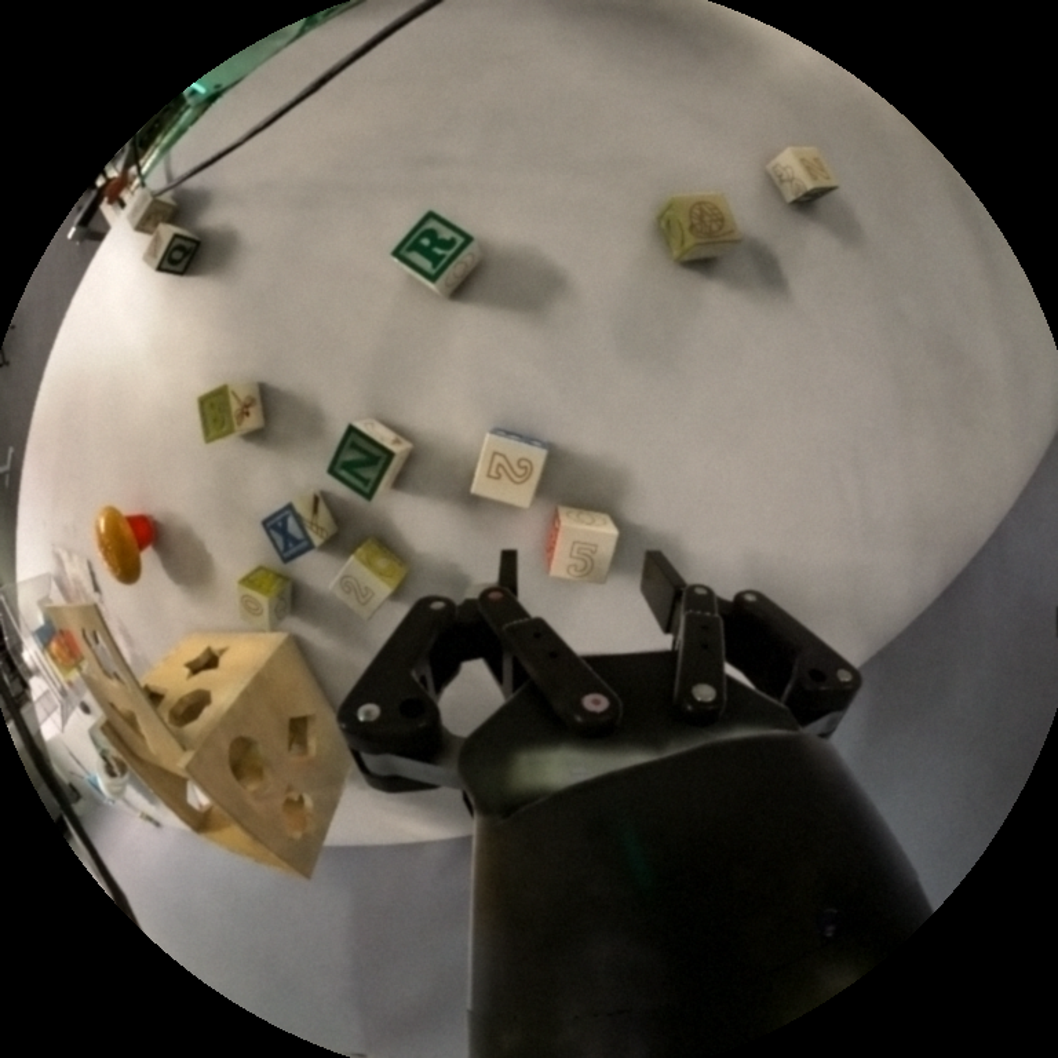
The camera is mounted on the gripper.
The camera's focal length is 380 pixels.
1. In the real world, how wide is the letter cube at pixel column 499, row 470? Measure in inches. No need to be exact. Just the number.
1
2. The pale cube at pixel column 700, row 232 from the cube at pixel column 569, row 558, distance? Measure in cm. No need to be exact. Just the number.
18
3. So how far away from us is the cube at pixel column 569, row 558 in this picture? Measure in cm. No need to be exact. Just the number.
19
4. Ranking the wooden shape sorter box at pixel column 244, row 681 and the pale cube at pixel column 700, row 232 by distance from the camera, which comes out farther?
wooden shape sorter box
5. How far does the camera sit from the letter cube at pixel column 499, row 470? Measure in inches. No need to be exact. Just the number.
7
